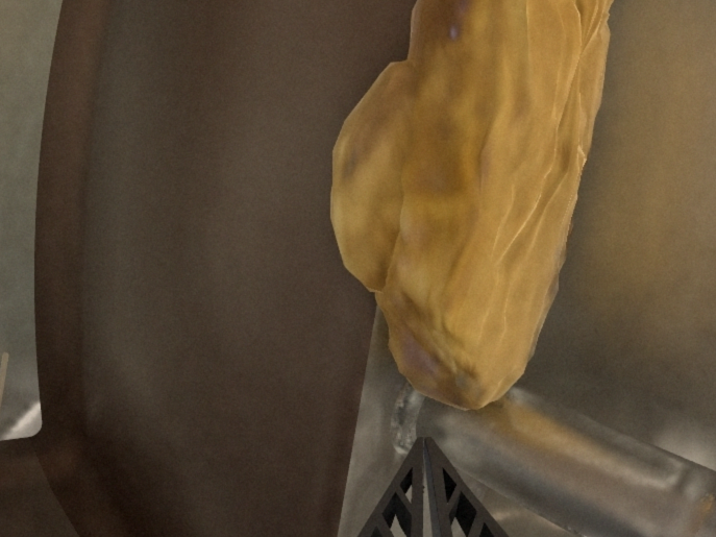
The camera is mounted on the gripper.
Prompt: What's the camera's distance to the spot at [673, 291] (millimetres)? Just the number.
Response: 143

Prompt: Is the spot at [673, 291] on the gripper's line, within 50 mm? (Y/N)
Response: N

